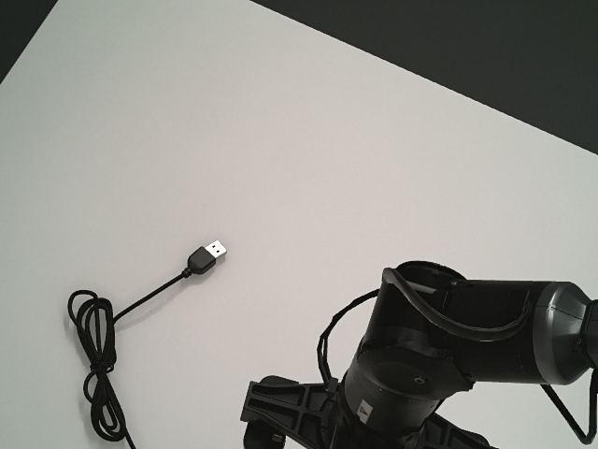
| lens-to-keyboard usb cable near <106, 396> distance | 1.68 m |
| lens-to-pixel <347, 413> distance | 1.44 m |
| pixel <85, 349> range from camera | 1.70 m |
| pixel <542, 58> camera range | 2.74 m |
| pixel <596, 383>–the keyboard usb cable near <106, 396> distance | 0.48 m |
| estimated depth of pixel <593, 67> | 2.73 m |
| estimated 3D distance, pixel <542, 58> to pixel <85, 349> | 1.15 m |
